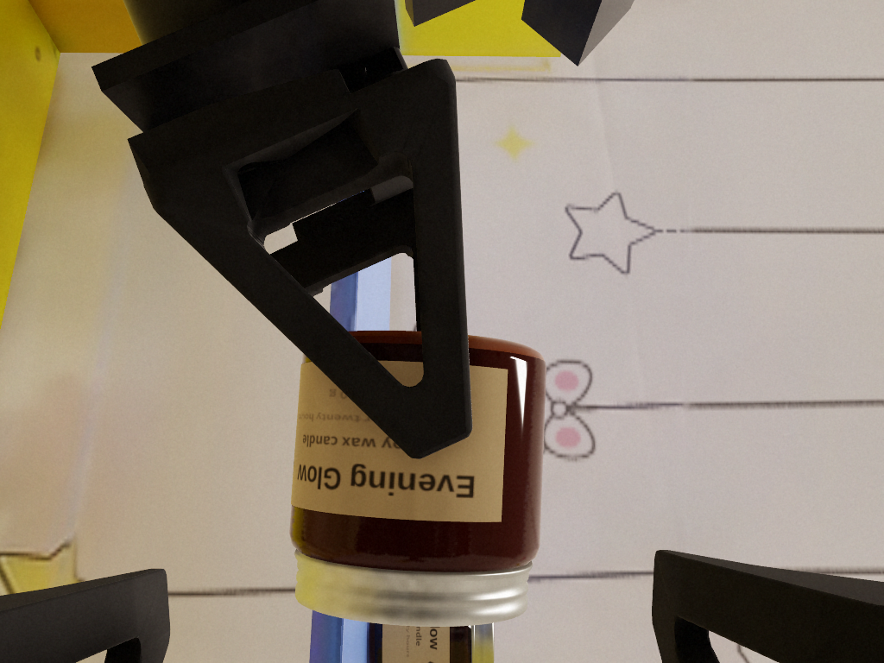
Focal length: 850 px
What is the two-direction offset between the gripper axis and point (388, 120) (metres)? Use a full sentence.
For a straight-on approach to point (388, 120), shift the end effector 0.005 m left and 0.086 m up.
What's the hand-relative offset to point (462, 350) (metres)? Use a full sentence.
The three-part move needed to put the fingertips on point (462, 350) is 0.010 m right, 0.038 m up and 0.034 m forward.
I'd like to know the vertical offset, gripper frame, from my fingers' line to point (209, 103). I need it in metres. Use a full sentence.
Measured in the wrist cam image, point (209, 103)'s vertical distance from the end effector's aim line is 0.092 m up.
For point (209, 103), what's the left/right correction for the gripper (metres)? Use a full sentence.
The side-to-side move that centers the gripper on point (209, 103) is 0.049 m left.
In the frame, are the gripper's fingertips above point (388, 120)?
No.
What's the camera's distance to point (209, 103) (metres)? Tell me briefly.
The camera sees point (209, 103) at a depth of 0.200 m.
